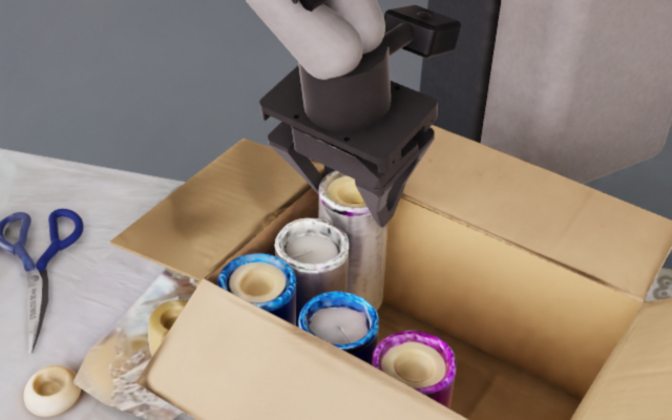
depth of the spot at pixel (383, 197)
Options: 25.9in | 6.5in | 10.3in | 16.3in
25.9in
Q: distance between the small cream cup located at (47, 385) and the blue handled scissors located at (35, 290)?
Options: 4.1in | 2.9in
4.1in
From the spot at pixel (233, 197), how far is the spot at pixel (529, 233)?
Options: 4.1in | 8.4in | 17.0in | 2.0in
8.4in
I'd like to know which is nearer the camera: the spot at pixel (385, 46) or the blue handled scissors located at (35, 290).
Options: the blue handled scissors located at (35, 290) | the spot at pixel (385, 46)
the spot at pixel (385, 46)
